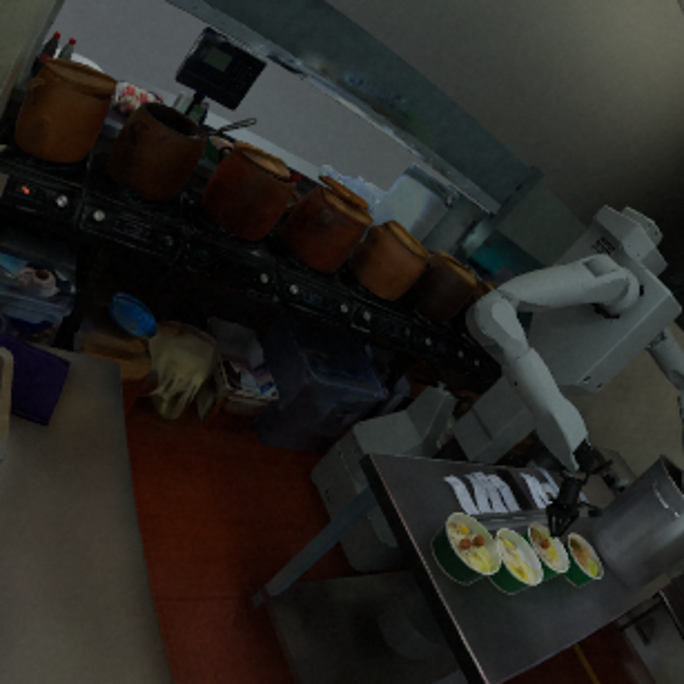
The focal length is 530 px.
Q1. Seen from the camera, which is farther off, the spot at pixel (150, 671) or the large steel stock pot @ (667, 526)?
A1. large steel stock pot @ (667, 526)

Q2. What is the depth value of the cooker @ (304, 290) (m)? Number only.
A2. 1.80

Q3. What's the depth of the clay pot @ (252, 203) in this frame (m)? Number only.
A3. 1.60

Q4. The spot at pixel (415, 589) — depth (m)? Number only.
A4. 1.64

